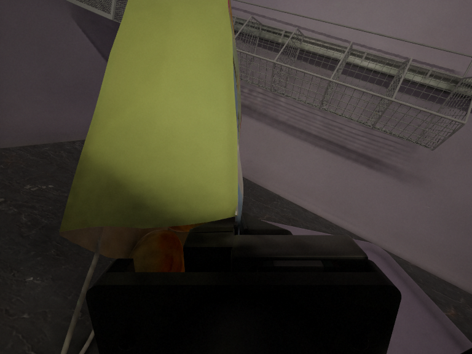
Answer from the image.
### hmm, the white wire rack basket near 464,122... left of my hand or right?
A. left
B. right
B

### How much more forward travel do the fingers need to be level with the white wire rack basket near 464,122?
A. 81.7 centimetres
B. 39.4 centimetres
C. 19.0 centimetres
C

